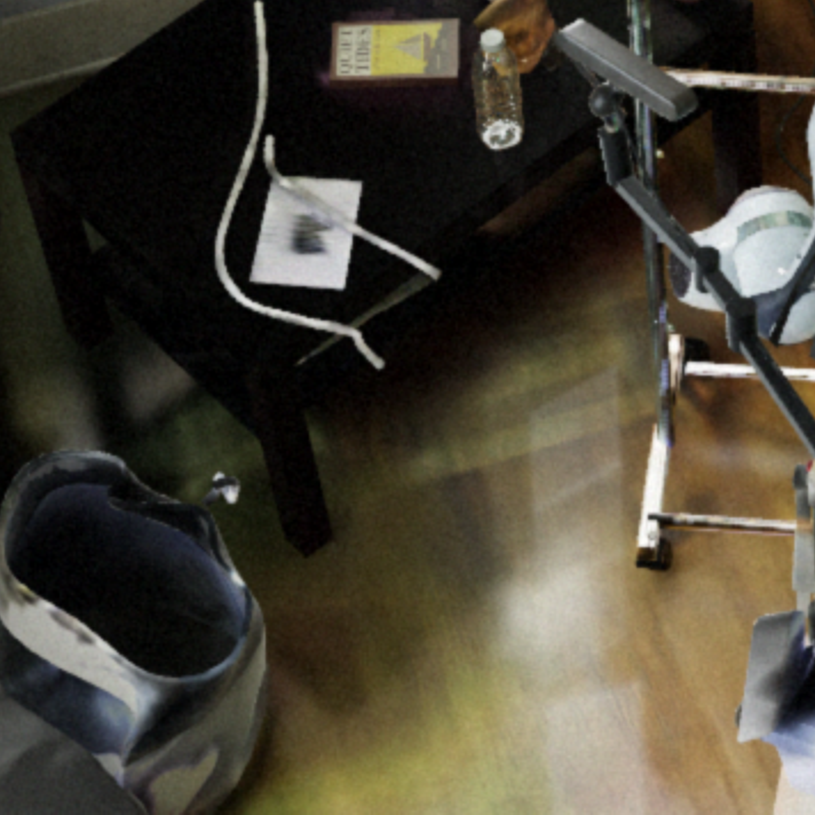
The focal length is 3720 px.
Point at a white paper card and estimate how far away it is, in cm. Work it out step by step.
Position in the image: (296, 239)
Edge pixels: (261, 229), (350, 247)
Size in the image = √((350 − 261)² + (247 − 229)²) = 91 px
True size ≈ 12.4 cm
Distance from the camera = focal length × true size ÷ size in the image = 3720 × 12.4 ÷ 91 = 506.9 cm
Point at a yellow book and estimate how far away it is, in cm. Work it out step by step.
Position in the image: (426, 46)
Edge pixels: (332, 55), (457, 52)
Size in the image = √((457 − 332)² + (55 − 52)²) = 125 px
True size ≈ 17.3 cm
Distance from the camera = focal length × true size ÷ size in the image = 3720 × 17.3 ÷ 125 = 514.8 cm
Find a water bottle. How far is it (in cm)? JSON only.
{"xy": [500, 81], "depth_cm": 493.1}
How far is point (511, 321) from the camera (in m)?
5.422
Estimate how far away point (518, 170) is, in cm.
501.9
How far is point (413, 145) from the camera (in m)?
5.051
